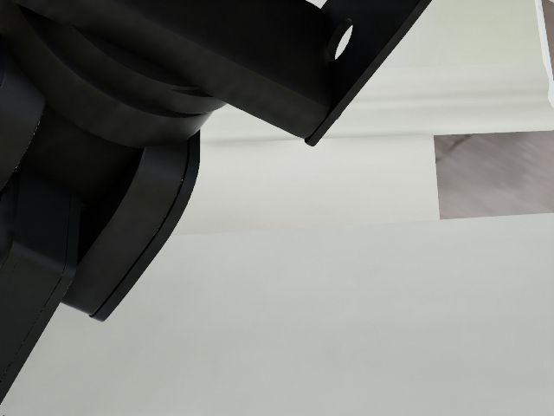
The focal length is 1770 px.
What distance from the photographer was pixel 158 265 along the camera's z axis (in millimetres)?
503

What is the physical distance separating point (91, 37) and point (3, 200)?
0.046m

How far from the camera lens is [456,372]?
1.524 ft

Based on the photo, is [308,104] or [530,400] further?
[530,400]

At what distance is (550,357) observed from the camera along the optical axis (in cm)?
46.6

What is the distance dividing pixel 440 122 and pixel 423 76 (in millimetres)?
24

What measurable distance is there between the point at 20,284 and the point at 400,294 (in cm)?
13.8

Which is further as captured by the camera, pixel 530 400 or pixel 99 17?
pixel 530 400

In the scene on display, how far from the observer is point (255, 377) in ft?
1.534

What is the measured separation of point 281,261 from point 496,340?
67mm

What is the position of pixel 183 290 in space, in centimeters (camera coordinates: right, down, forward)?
(-2.6, 2.3, 49.4)

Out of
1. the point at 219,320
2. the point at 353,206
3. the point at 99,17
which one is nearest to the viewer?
the point at 99,17

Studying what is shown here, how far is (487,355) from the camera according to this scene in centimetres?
46.8

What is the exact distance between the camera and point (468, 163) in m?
0.684

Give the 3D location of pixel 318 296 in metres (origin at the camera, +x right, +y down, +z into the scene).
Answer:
(0.012, 0.024, 0.489)

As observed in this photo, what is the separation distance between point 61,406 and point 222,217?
168 millimetres

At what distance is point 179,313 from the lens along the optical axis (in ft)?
1.600

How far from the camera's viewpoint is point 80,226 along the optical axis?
41.0cm

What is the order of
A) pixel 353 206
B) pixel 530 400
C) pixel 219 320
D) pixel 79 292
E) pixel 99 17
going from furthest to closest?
1. pixel 353 206
2. pixel 219 320
3. pixel 530 400
4. pixel 79 292
5. pixel 99 17

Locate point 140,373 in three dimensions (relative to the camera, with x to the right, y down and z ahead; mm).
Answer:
(-36, 44, 472)

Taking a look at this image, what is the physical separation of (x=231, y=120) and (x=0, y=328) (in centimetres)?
27.3

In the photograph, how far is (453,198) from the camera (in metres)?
0.669

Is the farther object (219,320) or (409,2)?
(219,320)
